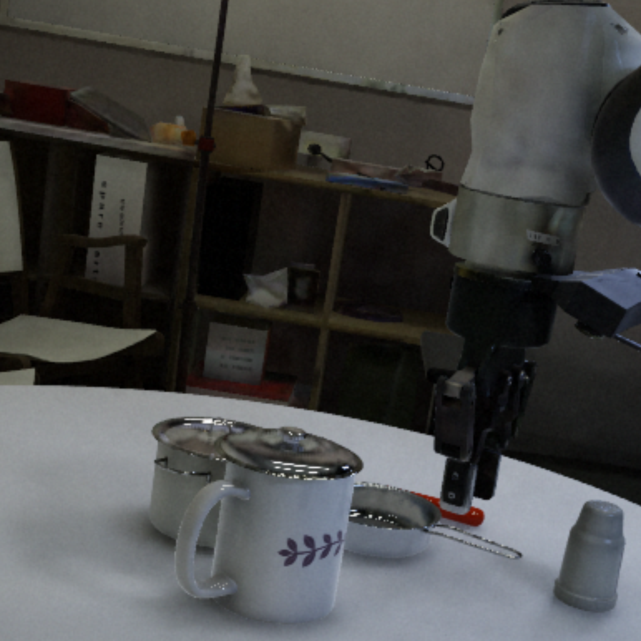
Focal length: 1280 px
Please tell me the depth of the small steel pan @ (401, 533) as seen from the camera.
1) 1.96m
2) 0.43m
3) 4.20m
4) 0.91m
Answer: 4
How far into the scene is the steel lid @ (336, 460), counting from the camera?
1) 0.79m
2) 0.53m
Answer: 1
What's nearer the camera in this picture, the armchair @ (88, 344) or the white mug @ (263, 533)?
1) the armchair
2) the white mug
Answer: 2
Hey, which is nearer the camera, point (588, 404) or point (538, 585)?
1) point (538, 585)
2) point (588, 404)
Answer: 1
